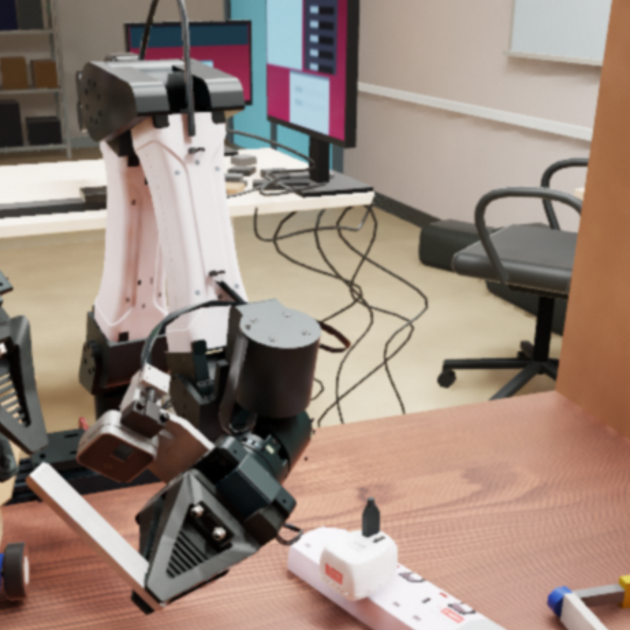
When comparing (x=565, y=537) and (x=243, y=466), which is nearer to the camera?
(x=243, y=466)

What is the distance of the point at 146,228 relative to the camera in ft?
2.684

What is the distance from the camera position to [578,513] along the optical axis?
0.919m

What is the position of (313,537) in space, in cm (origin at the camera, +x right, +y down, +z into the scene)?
(-0.1, 20.0, 82.1)

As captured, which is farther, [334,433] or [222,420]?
[334,433]

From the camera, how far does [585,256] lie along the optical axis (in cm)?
111.9

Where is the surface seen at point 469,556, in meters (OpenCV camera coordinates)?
(0.141, 0.222, 0.843)

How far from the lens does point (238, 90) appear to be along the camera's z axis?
2.371 ft

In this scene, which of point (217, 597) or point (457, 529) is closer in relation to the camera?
point (217, 597)

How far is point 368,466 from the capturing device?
1.003 m

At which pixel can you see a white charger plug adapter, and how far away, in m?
(375, 563), 0.735 m

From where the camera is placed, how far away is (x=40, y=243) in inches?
78.02

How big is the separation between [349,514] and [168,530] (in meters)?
0.379

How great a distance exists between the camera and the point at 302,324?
647mm

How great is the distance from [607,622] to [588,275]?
1.559ft

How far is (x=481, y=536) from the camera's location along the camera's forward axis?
876 millimetres

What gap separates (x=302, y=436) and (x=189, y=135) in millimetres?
242

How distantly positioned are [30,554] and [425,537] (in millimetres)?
370
